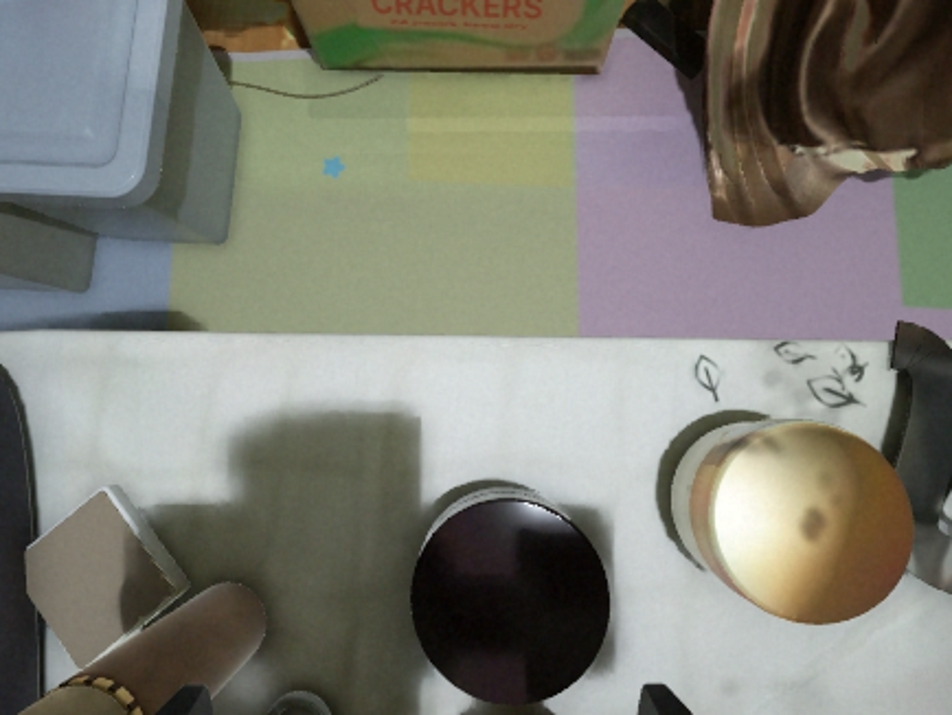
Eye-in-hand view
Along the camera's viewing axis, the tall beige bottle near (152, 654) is 0.159 m out.
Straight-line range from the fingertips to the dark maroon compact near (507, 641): 0.098 m.
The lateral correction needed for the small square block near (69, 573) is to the left.
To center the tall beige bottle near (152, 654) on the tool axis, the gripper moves 0.086 m left and 0.043 m down.
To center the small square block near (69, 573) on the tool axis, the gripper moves 0.156 m left and 0.064 m down.
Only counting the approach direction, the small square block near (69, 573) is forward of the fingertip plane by 0.104 m.
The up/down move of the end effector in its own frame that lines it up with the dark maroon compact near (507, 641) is 0.063 m down.
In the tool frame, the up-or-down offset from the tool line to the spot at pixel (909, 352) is 0.024 m up.
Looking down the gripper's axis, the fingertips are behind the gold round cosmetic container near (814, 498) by 0.081 m.
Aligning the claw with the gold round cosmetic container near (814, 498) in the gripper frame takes 0.132 m right and 0.010 m down.
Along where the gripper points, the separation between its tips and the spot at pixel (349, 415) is 0.139 m.
